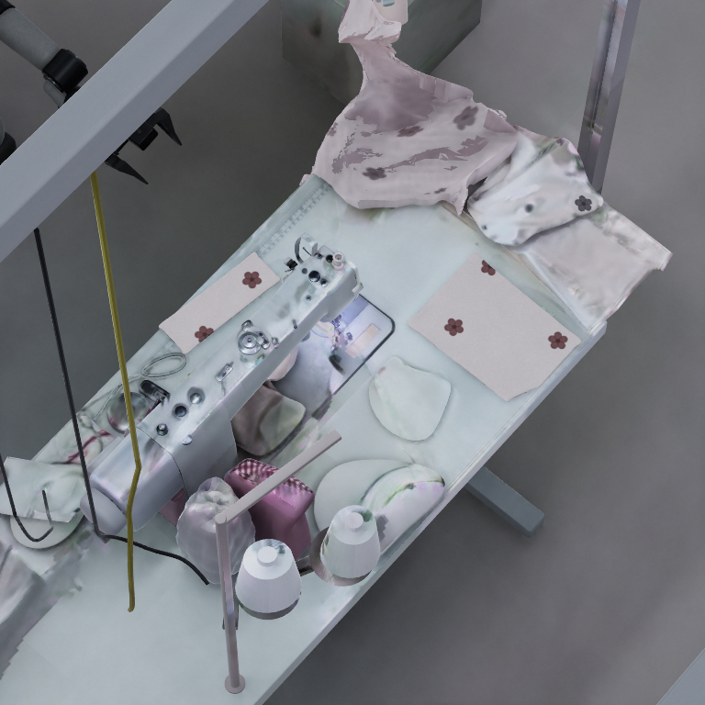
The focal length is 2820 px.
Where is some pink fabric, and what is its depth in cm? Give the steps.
Pixel: (427, 154)
Opposite edges: (340, 113), (471, 184)
Span in the image = √((471 - 340)² + (184 - 113)²) = 149 px
Real span ≈ 24.5 cm
Distance from the camera = focal length × real span / span in the image = 2820 × 24.5 / 149 = 463.7 cm
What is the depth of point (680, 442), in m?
5.273
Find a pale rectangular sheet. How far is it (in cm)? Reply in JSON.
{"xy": [577, 258], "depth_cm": 455.3}
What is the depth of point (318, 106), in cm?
555.7
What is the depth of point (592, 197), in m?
4.591
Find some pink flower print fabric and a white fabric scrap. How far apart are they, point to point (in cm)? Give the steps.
Pink flower print fabric: at (509, 348), depth ≈ 448.6 cm
White fabric scrap: at (404, 387), depth ≈ 445.0 cm
Difference in the image plane ≈ 17.8 cm
Depth difference = 448.6 - 445.0 = 3.6 cm
Straight-line distance = √(difference in the image plane² + depth difference²) = √(17.8² + 3.6²) = 18.2 cm
